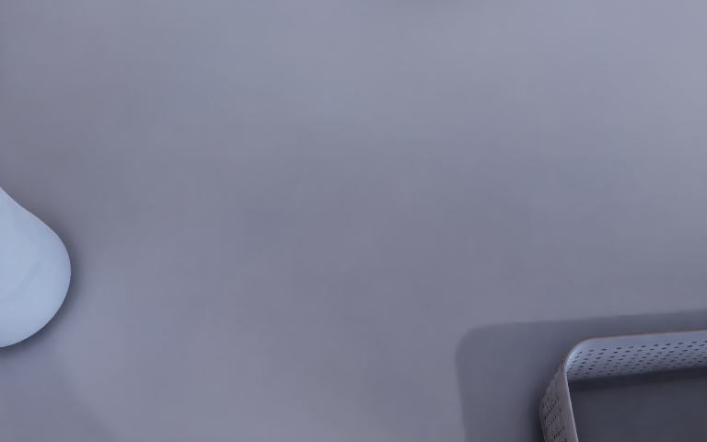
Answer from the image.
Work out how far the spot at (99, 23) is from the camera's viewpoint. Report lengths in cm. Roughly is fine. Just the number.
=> 44
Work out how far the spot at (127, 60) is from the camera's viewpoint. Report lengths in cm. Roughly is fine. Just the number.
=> 43
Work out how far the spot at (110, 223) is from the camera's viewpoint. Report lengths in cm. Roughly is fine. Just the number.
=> 38
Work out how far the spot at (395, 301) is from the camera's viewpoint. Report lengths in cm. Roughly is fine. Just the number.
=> 37
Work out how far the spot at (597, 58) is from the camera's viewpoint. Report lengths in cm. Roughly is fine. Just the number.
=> 44
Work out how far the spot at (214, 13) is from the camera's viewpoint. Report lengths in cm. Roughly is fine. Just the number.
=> 44
